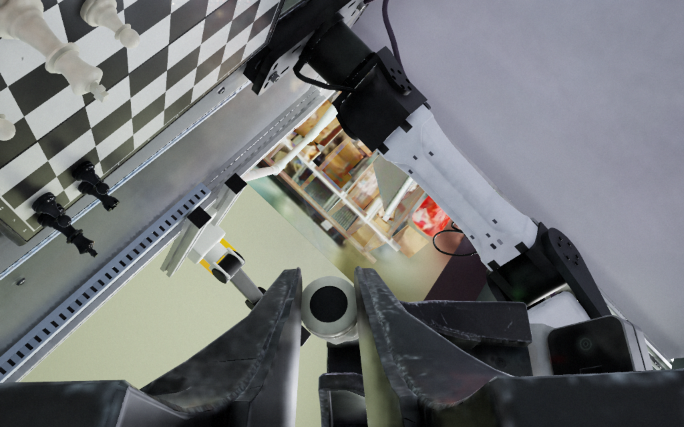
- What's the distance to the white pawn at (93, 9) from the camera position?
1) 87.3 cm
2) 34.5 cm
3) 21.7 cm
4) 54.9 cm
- 3
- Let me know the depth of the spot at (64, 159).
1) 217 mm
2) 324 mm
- 2
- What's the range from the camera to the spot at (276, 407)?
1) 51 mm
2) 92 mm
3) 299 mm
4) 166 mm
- 2
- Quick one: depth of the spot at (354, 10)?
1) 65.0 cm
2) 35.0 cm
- 1
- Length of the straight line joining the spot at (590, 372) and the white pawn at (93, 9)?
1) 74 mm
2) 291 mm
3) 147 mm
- 2
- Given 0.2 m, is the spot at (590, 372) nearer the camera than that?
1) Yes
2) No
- 2
